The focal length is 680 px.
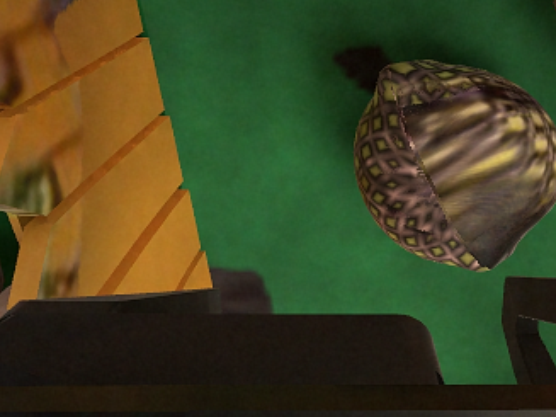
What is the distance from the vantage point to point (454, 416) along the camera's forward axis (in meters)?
0.080

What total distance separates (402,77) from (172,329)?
148 millimetres

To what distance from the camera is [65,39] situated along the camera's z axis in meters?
0.231

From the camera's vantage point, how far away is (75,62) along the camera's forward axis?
0.775 ft

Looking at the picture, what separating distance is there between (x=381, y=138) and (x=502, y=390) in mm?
156

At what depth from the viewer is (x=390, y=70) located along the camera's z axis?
230mm

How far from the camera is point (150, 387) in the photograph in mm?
89

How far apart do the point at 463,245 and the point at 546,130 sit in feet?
0.156

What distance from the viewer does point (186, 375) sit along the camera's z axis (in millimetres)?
98

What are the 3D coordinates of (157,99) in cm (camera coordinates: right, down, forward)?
(-5.0, -4.6, 29.1)

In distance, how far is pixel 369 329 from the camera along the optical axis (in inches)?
4.04

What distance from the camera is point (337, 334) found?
10.3 cm

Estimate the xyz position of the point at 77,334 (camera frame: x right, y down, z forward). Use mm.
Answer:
(-30, 19, 107)

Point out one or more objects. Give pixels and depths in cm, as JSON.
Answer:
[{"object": "netted fruit", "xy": [466, 137], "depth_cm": 21.7}]
